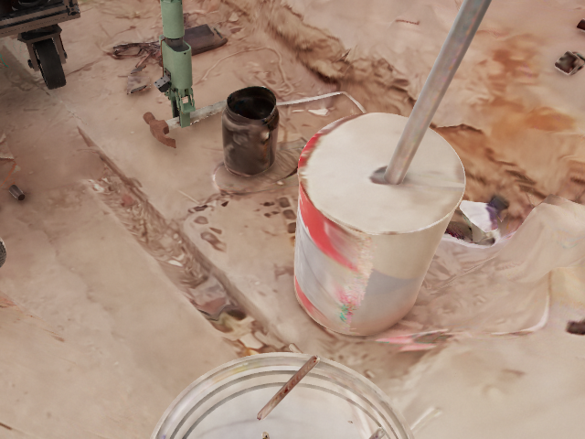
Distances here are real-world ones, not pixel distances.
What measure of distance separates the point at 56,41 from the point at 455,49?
1.17 meters

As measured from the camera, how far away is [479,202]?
1.63 m

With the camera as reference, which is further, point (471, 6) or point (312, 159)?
point (312, 159)

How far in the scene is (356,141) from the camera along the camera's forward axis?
129.5 cm

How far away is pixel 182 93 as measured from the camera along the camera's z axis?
5.553 feet

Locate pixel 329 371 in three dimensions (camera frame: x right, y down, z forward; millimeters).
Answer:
(49, 202, 990)

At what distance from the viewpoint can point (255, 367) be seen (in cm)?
99.9

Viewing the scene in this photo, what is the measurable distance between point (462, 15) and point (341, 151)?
1.254 feet

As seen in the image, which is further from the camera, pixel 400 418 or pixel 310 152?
pixel 310 152

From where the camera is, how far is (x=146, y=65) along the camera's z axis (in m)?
1.95

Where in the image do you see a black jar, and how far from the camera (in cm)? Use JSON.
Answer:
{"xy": [248, 151], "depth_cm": 165.4}

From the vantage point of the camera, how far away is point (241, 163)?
1.68 metres

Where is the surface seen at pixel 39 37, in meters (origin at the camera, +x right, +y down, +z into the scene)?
(-0.602, -0.432, 1.790)

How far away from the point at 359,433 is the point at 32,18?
3.924ft

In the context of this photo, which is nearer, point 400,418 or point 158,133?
point 400,418

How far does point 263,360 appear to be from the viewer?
1.00 metres

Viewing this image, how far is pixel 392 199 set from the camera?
1204 millimetres

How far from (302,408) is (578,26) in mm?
1122
